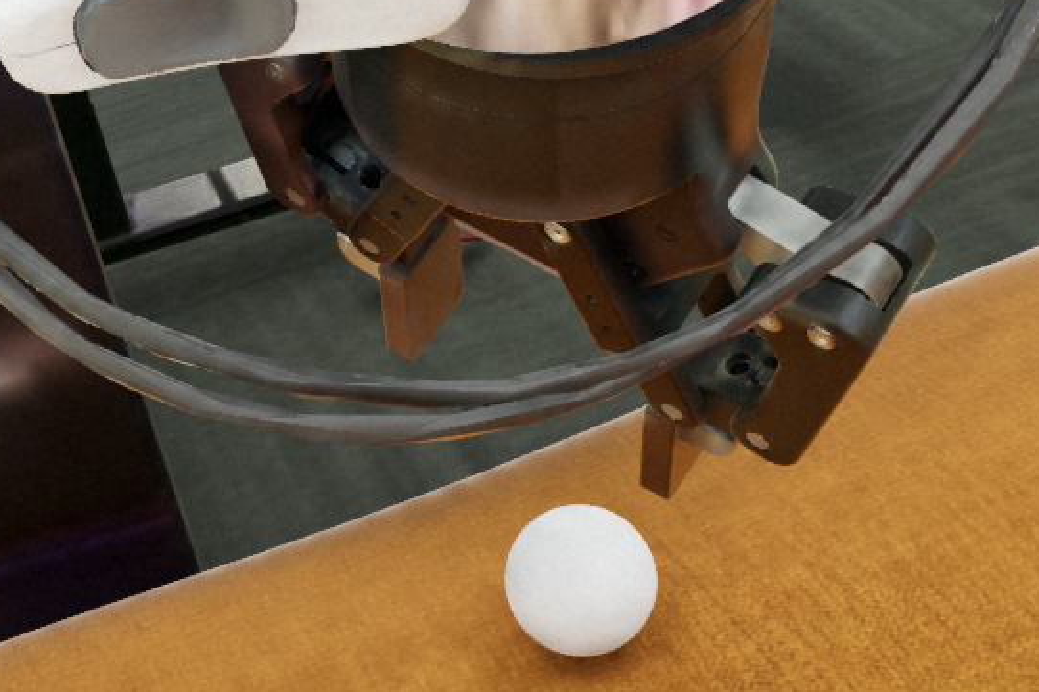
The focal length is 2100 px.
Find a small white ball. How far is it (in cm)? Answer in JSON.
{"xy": [600, 585], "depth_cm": 50.5}
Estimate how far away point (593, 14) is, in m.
0.29
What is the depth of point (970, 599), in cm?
50.8
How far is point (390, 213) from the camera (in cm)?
41.2
